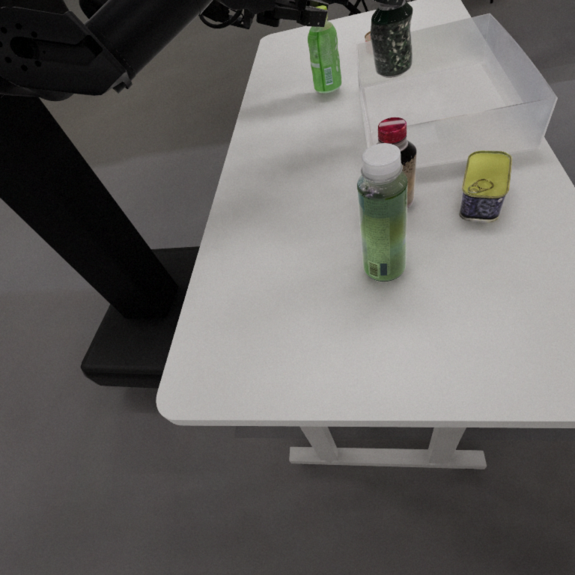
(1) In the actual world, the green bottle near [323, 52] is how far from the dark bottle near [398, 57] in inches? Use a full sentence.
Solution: The distance of the green bottle near [323, 52] from the dark bottle near [398, 57] is about 7.7 inches.
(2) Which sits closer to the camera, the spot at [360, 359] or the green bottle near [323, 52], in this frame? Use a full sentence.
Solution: Comparing how far the spot at [360, 359] and the green bottle near [323, 52] are from the camera, the nearer is the spot at [360, 359].
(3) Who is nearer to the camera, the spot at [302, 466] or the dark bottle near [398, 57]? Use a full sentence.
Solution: Looking at the spot at [302, 466] and the dark bottle near [398, 57], what sits nearer the lens is the dark bottle near [398, 57].
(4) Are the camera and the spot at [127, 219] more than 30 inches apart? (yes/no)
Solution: Yes.
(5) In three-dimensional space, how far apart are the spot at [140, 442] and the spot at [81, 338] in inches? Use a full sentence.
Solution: The spot at [140, 442] and the spot at [81, 338] are 24.4 inches apart.
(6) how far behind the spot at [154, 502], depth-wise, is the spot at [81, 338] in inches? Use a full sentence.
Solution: The depth gap between the spot at [154, 502] and the farther spot at [81, 338] is 19.3 inches.
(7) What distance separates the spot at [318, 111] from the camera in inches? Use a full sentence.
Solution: The z-distance from the camera to the spot at [318, 111] is 32.1 inches.
